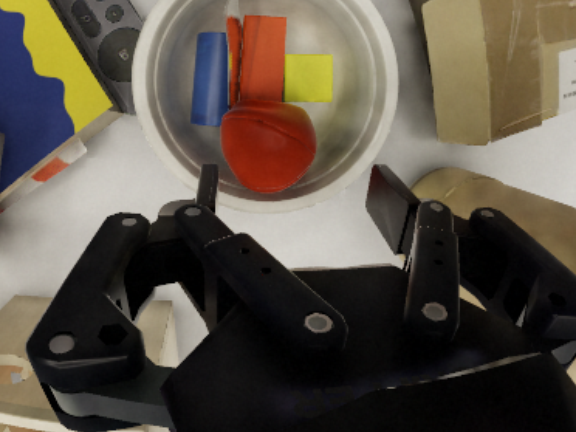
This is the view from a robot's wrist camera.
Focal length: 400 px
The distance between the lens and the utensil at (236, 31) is 0.212 m.
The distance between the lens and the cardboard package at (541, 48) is 0.233 m.
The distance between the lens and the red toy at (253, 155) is 0.209 m.
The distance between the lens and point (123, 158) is 0.266 m.
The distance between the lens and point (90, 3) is 0.223 m.
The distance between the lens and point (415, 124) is 0.297 m.
